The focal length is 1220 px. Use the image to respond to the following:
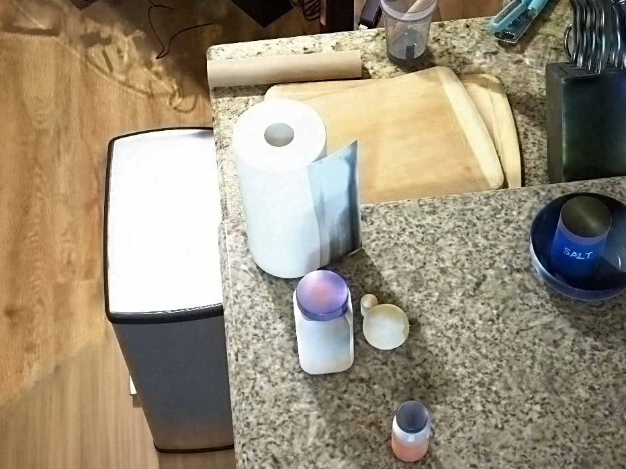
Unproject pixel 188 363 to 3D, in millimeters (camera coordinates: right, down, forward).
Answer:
(-244, 254, 2386)

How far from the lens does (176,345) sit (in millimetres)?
2316

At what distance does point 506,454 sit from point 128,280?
0.850 metres

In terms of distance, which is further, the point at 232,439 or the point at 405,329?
the point at 232,439

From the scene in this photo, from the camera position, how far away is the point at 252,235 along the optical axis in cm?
181.4

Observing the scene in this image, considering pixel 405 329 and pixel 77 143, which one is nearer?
pixel 405 329

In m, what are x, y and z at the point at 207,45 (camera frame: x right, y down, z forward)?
(-0.296, -0.530, 3.409)

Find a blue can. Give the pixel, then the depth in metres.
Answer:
[577,243], 1.765 metres

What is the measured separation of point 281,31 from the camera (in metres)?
3.429

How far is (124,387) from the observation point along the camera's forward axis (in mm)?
2849

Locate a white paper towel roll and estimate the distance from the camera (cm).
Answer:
(314, 229), 178.0 cm

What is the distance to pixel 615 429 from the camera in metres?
1.723

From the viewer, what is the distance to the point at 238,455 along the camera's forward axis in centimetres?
172.4

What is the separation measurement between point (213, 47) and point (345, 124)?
32.7 centimetres

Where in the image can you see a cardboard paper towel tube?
(246, 67)

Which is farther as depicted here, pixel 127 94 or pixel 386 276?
pixel 127 94

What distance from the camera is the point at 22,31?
3.460m

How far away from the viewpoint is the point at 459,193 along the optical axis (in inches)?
80.54

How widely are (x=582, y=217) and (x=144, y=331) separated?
2.910ft

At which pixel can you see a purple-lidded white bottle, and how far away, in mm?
[330, 294], 1652 mm

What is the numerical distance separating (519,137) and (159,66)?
1.488 meters
